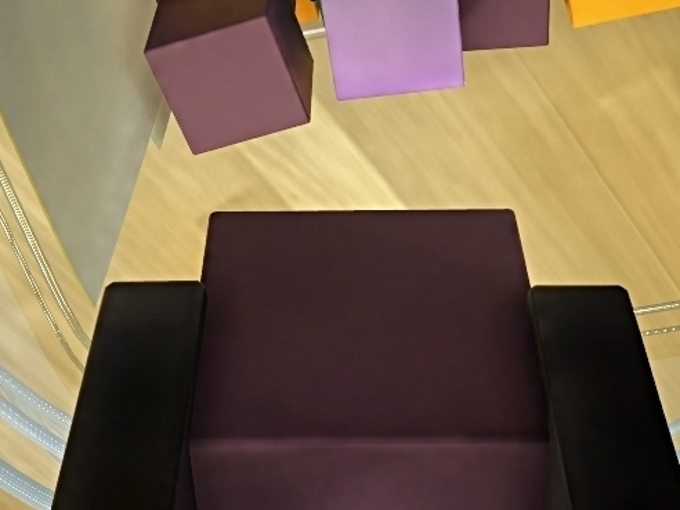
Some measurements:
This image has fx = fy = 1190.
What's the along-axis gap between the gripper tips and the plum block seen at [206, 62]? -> The plum block seen at [206, 62]: 0.132 m.
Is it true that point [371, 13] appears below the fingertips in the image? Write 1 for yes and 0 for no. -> 0.
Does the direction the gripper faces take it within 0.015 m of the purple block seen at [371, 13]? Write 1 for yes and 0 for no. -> 0
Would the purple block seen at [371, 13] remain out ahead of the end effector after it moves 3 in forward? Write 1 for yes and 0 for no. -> 1
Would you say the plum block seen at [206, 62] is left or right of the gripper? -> Left.
